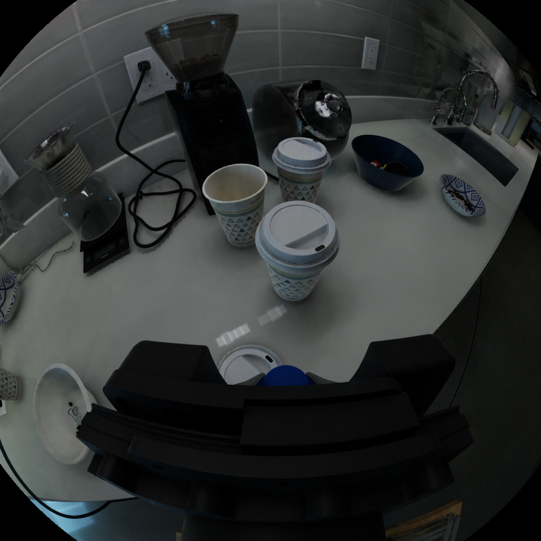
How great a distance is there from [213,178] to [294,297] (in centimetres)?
20.5

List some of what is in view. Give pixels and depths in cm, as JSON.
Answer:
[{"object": "white lid", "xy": [292, 245], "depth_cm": 22.1}, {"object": "open paper cup", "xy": [234, 211], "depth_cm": 28.6}, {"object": "glass coffee maker", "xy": [63, 156], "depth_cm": 23.3}, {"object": "blue patterned bowl", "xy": [450, 180], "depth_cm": 44.2}, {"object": "black coffee grinder", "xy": [203, 94], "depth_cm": 24.8}]

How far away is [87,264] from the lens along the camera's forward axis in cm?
34.9

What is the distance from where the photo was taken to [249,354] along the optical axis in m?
0.269

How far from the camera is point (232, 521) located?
2.6 centimetres

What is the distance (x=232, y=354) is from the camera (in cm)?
26.7

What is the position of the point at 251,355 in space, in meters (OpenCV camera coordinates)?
(-0.024, 0.106, 0.271)

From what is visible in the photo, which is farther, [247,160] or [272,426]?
[247,160]

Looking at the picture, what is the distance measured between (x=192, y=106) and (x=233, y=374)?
0.361 metres

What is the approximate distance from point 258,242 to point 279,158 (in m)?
0.160

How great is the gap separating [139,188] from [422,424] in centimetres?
56.4

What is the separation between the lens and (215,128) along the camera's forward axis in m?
0.276

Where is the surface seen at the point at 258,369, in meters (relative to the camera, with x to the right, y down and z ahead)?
(-0.015, 0.121, 0.262)

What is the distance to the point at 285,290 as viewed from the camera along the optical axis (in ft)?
0.941

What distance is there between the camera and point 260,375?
5.08 inches

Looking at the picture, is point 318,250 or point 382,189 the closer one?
point 318,250

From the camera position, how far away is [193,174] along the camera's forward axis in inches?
13.46
